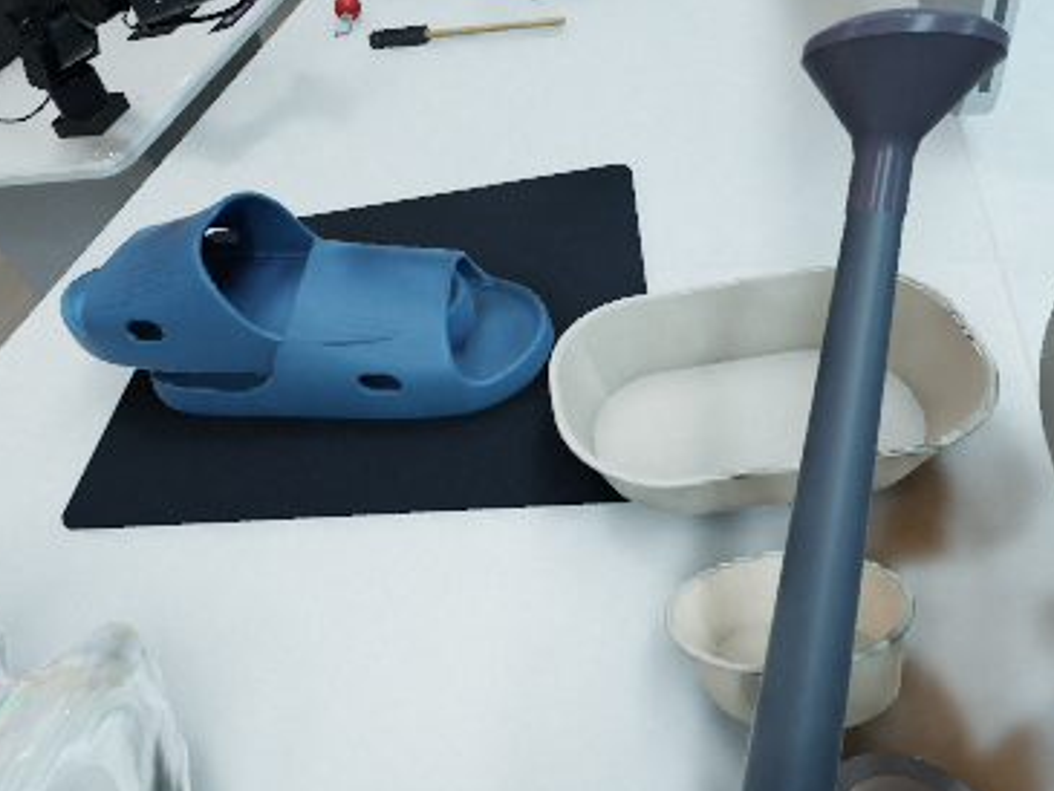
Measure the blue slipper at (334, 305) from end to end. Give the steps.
Actual size ≈ 32.6 cm
Edge pixels: (61, 298), (548, 312)
Size in pixels = √((548 − 61)² + (312 − 298)²) = 487 px
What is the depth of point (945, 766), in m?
0.279
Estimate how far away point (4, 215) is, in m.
1.412
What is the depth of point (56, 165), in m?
0.918
